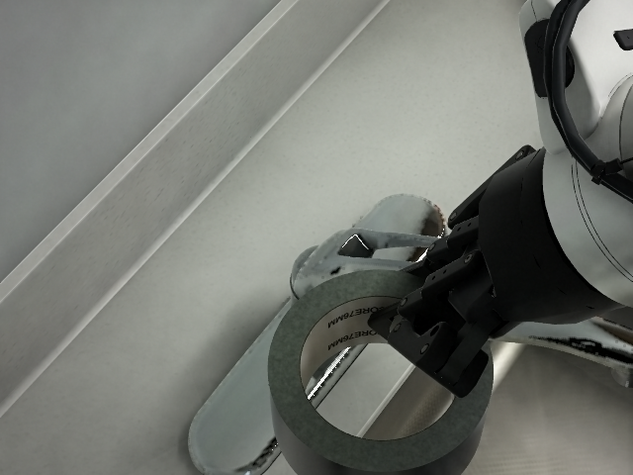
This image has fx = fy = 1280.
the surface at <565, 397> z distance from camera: 40.1 in
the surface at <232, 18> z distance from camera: 34.0 in
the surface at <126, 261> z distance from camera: 35.1 in
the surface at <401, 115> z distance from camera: 38.6 in
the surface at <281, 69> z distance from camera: 37.3 in
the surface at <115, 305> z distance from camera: 35.0 in
